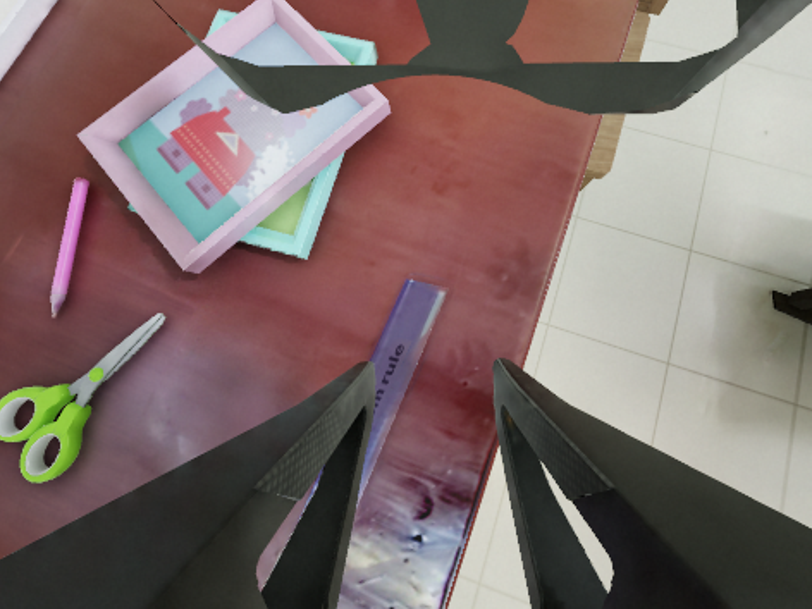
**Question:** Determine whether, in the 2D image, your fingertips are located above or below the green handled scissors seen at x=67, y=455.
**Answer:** above

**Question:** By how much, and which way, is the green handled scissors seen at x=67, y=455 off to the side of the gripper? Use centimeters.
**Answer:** left by 24.6 cm

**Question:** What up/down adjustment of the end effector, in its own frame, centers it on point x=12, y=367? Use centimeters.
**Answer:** down by 7.0 cm

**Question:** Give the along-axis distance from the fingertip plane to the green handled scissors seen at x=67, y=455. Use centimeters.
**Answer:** 5.3 cm

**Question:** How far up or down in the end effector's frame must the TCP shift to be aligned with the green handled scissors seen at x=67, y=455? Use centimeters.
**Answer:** down by 11.3 cm

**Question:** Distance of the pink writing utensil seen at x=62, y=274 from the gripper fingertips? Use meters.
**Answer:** 0.302 m

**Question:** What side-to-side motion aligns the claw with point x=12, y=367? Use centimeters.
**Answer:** left by 30.9 cm

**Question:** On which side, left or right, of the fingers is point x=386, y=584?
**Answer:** left

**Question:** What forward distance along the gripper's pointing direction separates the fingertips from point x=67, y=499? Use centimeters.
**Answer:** 4.4 cm

